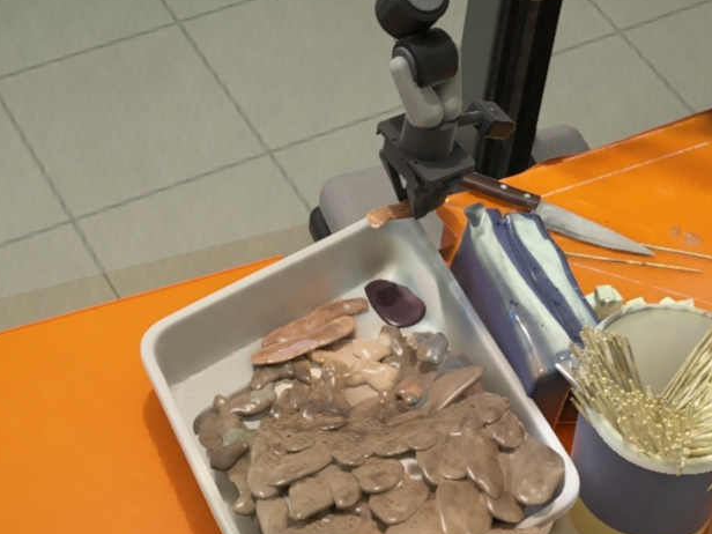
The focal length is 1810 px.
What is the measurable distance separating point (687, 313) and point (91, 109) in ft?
5.443

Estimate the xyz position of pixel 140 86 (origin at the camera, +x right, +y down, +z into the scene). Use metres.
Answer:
(-0.396, -0.333, 3.332)

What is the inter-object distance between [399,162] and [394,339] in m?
0.206

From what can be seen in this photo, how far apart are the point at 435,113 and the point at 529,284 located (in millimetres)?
217

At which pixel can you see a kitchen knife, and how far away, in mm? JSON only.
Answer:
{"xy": [539, 206], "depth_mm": 2195}

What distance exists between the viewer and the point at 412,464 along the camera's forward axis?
6.032ft

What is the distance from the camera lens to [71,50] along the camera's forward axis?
338.1 cm

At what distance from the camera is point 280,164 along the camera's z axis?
3227 millimetres

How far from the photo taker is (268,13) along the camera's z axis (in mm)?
3486

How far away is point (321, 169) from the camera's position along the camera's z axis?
322.6 cm

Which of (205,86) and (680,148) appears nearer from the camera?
(680,148)

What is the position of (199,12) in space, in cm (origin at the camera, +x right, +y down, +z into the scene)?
(-30.0, -48.8, 347.4)

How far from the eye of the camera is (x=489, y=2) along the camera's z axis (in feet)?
8.497

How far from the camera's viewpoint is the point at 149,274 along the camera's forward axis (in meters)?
3.040

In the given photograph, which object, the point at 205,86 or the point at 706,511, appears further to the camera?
the point at 205,86

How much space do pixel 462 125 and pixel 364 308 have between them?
24.7cm

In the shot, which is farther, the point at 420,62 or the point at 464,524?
the point at 420,62

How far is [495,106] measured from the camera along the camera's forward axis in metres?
2.023

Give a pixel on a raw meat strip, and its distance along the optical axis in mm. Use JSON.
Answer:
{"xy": [356, 304], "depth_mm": 2074}
